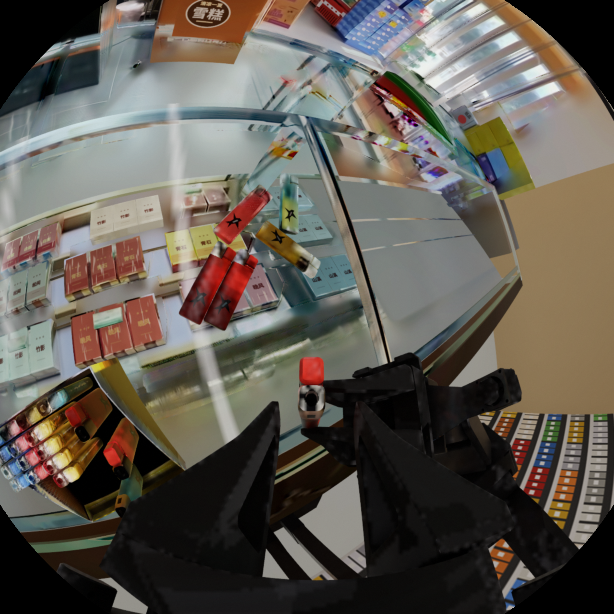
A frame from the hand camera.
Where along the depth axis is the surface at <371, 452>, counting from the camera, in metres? About 0.071 m
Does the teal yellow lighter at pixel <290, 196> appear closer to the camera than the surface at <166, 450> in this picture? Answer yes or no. No
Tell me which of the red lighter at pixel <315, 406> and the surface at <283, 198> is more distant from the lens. The surface at <283, 198>
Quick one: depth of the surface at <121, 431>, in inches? About 5.2 in
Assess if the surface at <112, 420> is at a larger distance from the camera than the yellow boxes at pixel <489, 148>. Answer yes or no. No
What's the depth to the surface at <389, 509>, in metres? About 0.067 m
